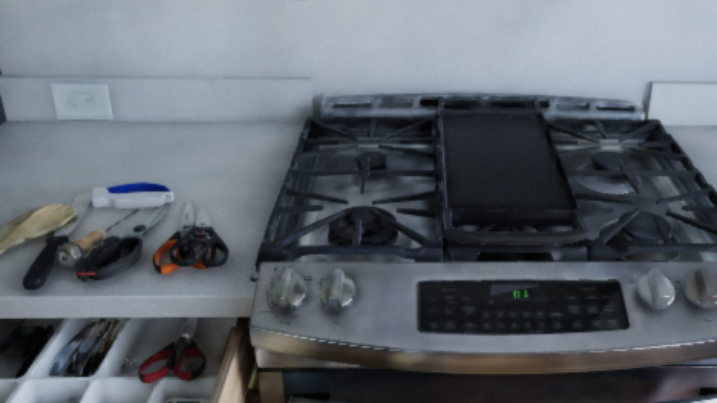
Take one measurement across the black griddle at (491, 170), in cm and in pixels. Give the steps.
Actual size ≈ 21.8 cm
Endpoints: (441, 173), (563, 167)
Apparent size = √((563 - 441)² + (173 - 167)²) = 122 px
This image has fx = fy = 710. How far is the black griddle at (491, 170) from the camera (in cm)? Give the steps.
Distance = focal length · actual size / apparent size = 710 · 21.8 / 122 = 126.9 cm
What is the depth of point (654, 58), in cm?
158.1
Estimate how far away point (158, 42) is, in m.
1.523
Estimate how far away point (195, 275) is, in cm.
105.9
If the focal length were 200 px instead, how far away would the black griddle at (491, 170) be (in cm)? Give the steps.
Distance = focal length · actual size / apparent size = 200 · 21.8 / 122 = 35.7 cm
